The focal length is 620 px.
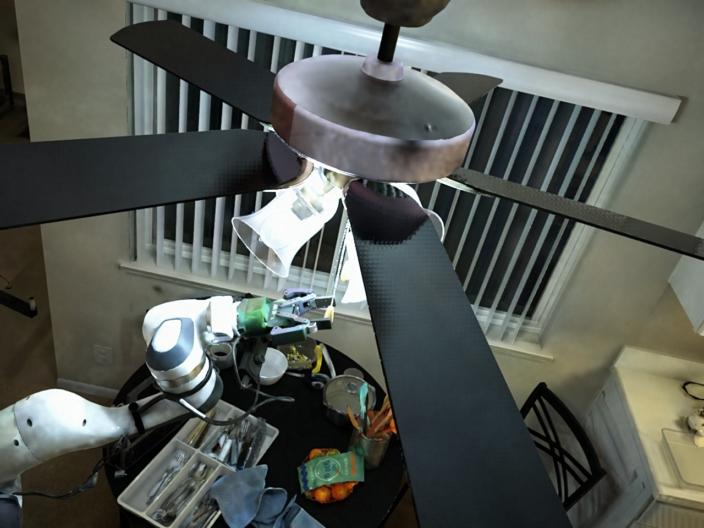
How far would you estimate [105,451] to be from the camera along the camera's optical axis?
2.044 metres

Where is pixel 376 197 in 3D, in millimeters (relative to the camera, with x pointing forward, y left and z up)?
(810, -32, 87)

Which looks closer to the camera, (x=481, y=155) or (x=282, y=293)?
(x=481, y=155)

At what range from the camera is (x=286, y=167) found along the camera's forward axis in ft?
2.807

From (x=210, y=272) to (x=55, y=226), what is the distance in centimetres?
65.1

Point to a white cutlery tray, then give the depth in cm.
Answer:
[150, 473], 200.2 cm

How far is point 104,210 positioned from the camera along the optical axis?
0.724 metres

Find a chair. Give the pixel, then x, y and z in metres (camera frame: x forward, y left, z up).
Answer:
(594, 461), at (2.277, -0.890, -0.723)

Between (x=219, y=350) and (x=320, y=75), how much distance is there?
1824mm

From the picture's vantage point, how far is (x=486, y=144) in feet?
7.607

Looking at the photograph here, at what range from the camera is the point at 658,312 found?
8.227ft

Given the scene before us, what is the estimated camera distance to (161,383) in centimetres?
108.0

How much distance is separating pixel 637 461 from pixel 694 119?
1.265m

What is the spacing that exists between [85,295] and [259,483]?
128.4 centimetres

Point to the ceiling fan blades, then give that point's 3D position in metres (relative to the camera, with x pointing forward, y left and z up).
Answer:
[437, 325], at (0.650, -0.089, -0.065)

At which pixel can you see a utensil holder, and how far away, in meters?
[364,435], 2.181 meters

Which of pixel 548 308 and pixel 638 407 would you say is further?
pixel 548 308

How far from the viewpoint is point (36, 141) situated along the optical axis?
2334 millimetres

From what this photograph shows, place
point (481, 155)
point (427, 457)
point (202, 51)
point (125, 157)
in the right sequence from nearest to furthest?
point (427, 457) → point (125, 157) → point (202, 51) → point (481, 155)

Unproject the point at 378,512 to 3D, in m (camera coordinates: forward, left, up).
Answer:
(2.056, -0.088, -0.824)

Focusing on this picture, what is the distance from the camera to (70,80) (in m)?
2.184

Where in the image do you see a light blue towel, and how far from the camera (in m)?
(240,498), 1.926 m
